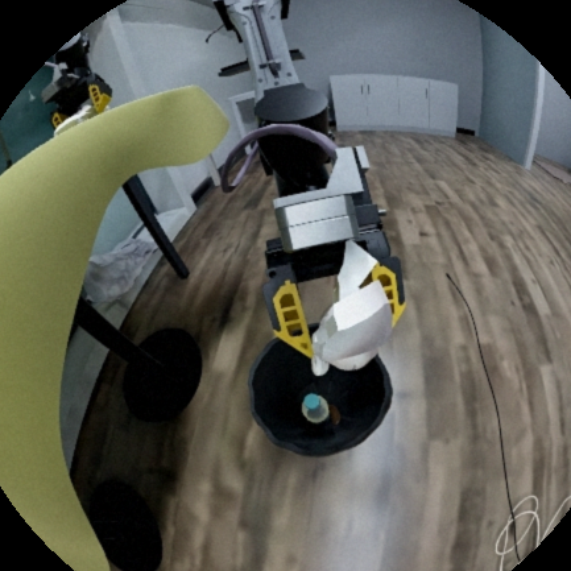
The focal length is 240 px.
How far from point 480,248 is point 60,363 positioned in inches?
54.52

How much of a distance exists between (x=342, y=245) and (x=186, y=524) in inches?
33.07

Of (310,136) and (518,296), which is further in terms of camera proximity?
(518,296)

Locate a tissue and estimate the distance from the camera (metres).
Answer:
[368, 325], 0.127 metres

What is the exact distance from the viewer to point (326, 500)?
0.423 meters

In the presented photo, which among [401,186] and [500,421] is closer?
[500,421]

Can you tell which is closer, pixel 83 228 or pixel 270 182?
pixel 83 228

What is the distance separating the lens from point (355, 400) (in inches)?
20.13

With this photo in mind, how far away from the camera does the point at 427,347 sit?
64.2 cm

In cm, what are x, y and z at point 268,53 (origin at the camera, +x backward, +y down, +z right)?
(-16.9, -25.0, -2.1)

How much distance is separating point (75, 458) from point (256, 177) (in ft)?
7.132

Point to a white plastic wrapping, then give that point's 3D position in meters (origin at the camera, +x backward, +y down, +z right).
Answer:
(102, 281), at (-0.985, -0.040, -0.954)

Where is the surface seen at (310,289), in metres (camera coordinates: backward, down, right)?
(-0.901, 0.015, 0.095)

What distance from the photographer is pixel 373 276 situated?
0.172 metres

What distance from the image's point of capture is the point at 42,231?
0.150 meters

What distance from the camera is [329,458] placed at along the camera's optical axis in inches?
19.81

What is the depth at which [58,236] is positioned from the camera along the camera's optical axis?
0.170 meters

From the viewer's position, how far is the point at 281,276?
17.9 centimetres

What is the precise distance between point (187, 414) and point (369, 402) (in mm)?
583
